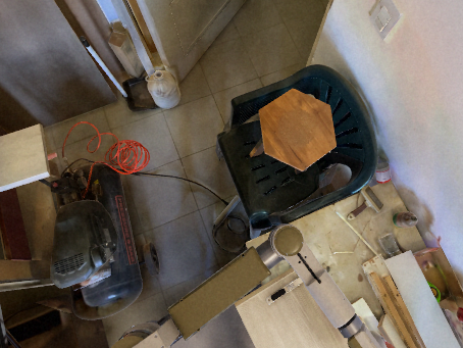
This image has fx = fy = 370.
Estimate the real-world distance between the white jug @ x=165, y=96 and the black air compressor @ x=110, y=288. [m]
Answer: Approximately 0.98 m.
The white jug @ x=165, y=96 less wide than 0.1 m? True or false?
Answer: False.
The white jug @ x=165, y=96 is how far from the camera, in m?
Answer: Approximately 2.03 m.
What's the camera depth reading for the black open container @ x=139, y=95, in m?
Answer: Approximately 2.23 m.
